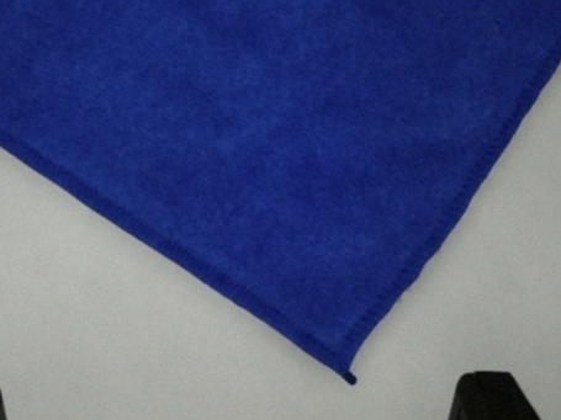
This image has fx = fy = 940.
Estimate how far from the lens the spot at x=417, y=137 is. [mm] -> 334
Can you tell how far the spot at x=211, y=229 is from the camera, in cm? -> 32.4
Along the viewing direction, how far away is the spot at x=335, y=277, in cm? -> 32.2
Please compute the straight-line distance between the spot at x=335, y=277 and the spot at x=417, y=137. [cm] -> 5.8
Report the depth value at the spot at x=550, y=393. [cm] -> 31.9
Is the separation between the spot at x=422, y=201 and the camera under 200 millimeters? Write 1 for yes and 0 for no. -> 0
